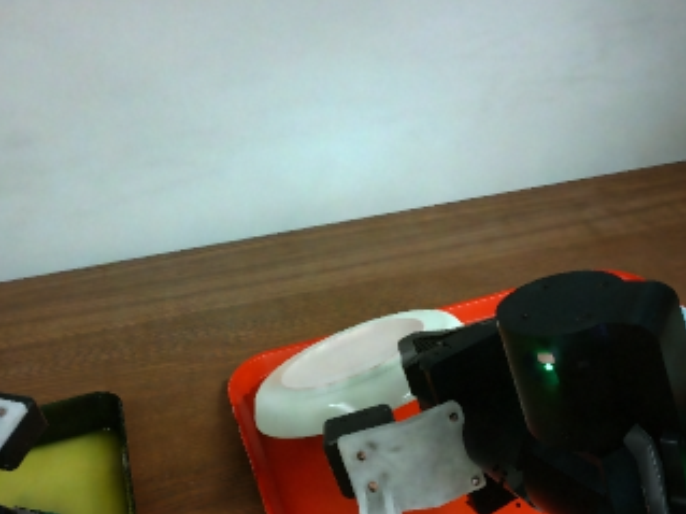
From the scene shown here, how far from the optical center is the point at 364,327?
26.09 inches

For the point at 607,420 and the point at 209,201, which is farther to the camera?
the point at 209,201

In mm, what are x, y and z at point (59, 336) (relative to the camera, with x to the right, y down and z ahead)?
(-296, 83, 770)

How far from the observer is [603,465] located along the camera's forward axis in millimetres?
327

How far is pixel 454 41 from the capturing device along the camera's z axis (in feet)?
2.86

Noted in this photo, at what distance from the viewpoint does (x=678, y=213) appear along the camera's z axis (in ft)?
2.94

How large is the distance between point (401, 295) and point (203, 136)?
11.34 inches

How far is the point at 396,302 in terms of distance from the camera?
2.563 feet

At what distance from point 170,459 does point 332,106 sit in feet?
1.48

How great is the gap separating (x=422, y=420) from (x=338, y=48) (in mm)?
539

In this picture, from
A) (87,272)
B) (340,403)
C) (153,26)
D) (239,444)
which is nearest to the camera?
(340,403)

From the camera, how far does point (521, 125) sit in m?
0.94

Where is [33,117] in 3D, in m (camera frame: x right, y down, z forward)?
(-0.337, -0.153, 0.801)

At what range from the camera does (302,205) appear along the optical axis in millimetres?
925

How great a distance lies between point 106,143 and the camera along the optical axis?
32.81 inches

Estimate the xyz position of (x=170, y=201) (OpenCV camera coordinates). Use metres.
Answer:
(-0.203, -0.066, 0.883)

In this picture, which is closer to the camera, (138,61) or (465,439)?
(465,439)

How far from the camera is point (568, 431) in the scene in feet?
1.08

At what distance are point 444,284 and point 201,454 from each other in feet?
1.05

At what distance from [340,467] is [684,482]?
0.577ft

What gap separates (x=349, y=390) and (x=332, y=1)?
46.9 cm

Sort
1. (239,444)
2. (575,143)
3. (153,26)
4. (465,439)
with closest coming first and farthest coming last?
(465,439) < (239,444) < (153,26) < (575,143)

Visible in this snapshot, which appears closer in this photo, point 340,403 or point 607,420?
point 607,420
